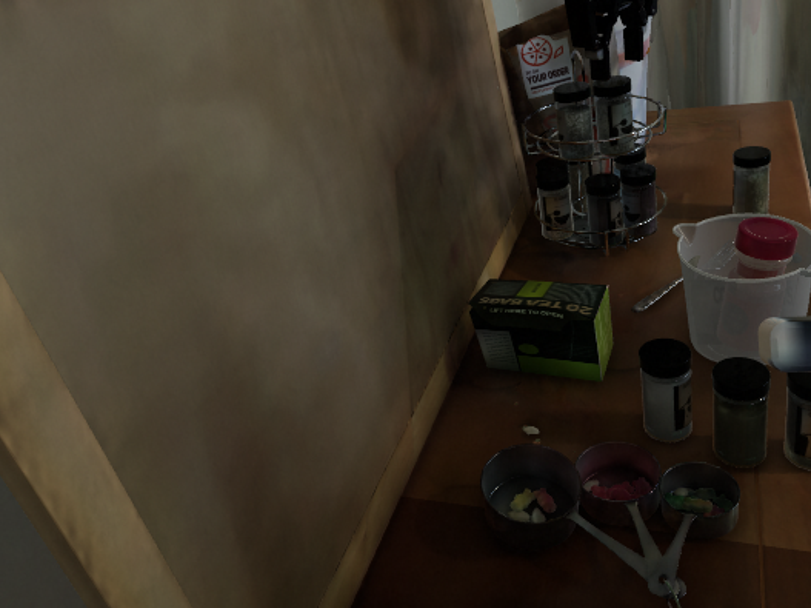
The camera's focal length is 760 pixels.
**Question:** Estimate the physical length of the green box seen at (528, 316) from the picture.
**Answer:** 15.0cm.

**Question:** Straight-line distance, the spice jar seen at (664, 373) to the measuring cups seen at (536, 465)?
**Answer:** 14.0cm.

**Question:** How much is the width of the green box seen at (528, 316)?
**Answer:** 10.1cm.

**Question:** Estimate the distance from the camera to the green box seen at (528, 316).
**Answer:** 79.2cm.

